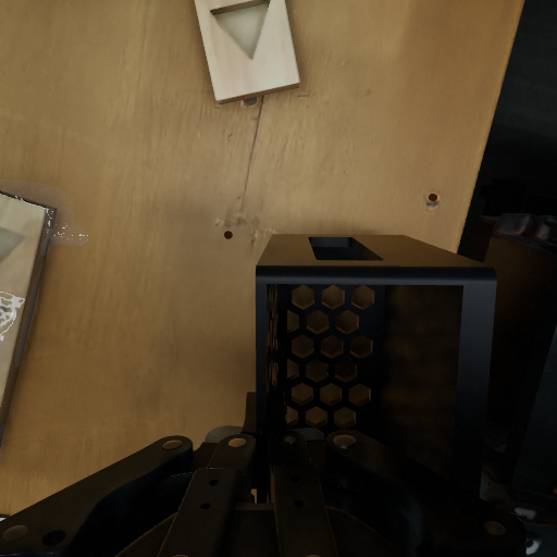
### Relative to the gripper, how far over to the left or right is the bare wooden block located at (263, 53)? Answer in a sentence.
For the fingers to line up with the bare wooden block located at (263, 53), the hand should shift 0.3 cm left.

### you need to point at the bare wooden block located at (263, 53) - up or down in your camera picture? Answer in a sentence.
In the wrist camera image, pointing straight at the bare wooden block located at (263, 53) requires the gripper to move up.

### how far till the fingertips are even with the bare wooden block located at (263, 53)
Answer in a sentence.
The forward distance from the fingertips along the gripper's axis to the bare wooden block located at (263, 53) is 11.7 cm.

